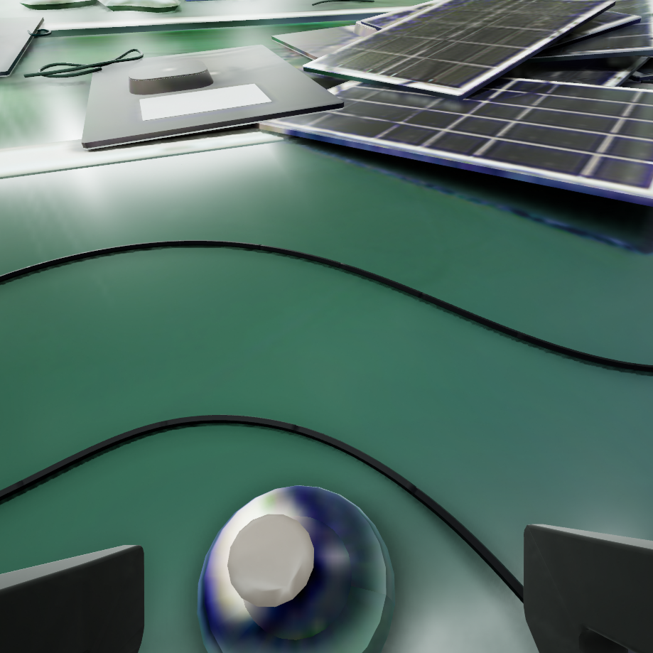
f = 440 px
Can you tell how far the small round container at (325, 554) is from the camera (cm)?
8.3 cm.
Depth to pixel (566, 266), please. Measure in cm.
18.2 cm.
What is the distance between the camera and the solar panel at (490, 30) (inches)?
14.8 in.
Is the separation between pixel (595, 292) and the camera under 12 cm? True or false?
False.
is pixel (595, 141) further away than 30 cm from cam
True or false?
False.
